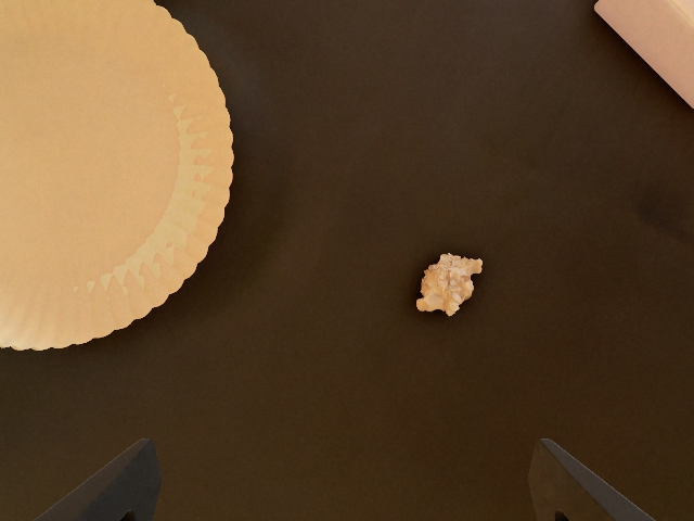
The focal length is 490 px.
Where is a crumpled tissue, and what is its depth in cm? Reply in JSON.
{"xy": [440, 278], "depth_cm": 25.7}
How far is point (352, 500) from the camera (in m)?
0.278
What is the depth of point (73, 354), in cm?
27.8
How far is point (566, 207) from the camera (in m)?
0.281
